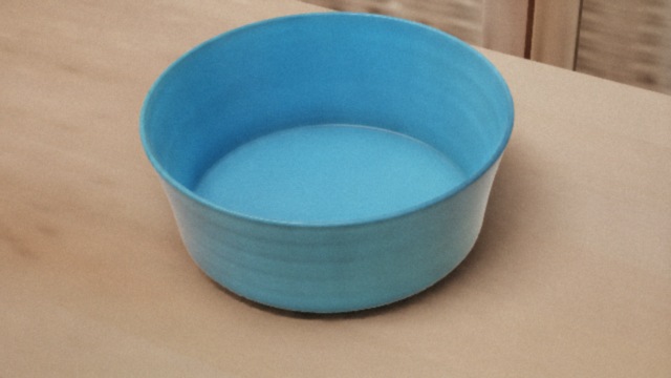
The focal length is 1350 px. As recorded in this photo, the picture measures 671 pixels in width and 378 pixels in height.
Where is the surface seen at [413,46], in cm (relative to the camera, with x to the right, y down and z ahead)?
(2.7, -4.9, 46.5)

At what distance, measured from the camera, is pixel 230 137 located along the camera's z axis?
1.553 ft

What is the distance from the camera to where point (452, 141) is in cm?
46.4

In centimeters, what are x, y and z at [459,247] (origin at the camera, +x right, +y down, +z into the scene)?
(3.8, 1.8, 41.7)

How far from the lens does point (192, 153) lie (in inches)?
18.01

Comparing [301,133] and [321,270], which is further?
[301,133]

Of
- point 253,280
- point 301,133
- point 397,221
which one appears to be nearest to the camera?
point 397,221

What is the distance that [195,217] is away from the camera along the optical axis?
0.401m

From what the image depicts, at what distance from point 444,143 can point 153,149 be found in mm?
106

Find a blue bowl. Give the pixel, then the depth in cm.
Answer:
(273, 180), 46.3 cm

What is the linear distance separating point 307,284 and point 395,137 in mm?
97

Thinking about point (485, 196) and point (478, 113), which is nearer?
point (485, 196)

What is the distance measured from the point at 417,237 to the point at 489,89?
70mm

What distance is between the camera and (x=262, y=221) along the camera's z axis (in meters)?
0.381

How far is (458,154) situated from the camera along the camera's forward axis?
463 millimetres

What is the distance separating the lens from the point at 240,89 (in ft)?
1.542

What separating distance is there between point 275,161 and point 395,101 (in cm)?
4.8

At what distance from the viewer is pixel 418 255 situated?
1.318 feet
